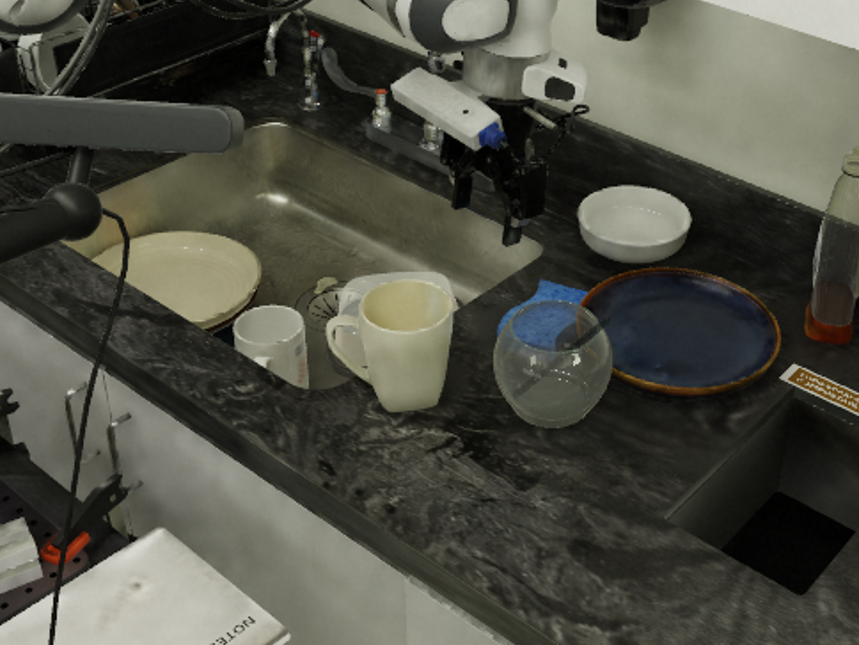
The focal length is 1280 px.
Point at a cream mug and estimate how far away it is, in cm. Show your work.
Pixel: (416, 374)
Edge pixels: (389, 280), (389, 411)
Apparent size = 411 − 280 = 131 px
True size ≈ 13.2 cm
Depth = focal length × true size / apparent size = 1280 × 13.2 / 131 = 129.0 cm
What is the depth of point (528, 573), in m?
1.125
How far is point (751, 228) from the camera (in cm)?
154.1
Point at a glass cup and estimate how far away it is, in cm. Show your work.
Pixel: (519, 370)
Edge pixels: (552, 300), (552, 428)
Apparent size = 428 − 300 = 128 px
True size ≈ 13.0 cm
Depth = focal length × true size / apparent size = 1280 × 13.0 / 128 = 130.0 cm
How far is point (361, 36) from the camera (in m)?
1.845
